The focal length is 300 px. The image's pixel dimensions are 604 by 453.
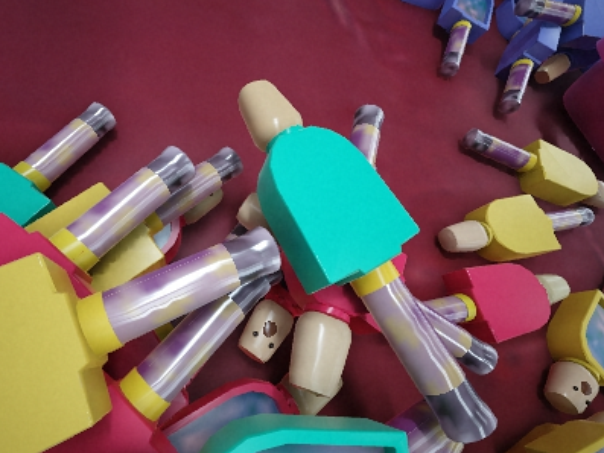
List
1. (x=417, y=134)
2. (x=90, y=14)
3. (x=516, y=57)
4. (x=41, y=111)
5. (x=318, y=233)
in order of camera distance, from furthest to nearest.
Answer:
1. (x=516, y=57)
2. (x=417, y=134)
3. (x=90, y=14)
4. (x=41, y=111)
5. (x=318, y=233)

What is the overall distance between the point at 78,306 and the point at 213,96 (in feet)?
0.770

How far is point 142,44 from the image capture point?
262 mm

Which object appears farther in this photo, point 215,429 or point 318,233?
point 215,429

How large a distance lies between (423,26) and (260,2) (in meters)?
0.237

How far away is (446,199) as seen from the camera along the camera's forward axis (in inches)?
13.03

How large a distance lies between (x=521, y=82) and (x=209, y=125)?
38.2cm

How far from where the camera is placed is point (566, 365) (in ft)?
0.913

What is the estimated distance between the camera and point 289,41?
0.340m

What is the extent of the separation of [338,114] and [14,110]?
0.929ft

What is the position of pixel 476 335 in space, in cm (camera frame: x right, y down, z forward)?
(13.1, 8.6, 26.3)

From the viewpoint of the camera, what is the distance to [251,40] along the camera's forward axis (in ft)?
1.045

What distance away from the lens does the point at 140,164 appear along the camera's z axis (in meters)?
0.218

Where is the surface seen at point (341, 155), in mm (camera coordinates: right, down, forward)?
(16, -35, 154)

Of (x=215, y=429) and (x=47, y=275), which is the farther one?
(x=215, y=429)

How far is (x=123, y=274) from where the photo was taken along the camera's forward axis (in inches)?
5.49

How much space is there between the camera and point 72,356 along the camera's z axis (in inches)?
3.17
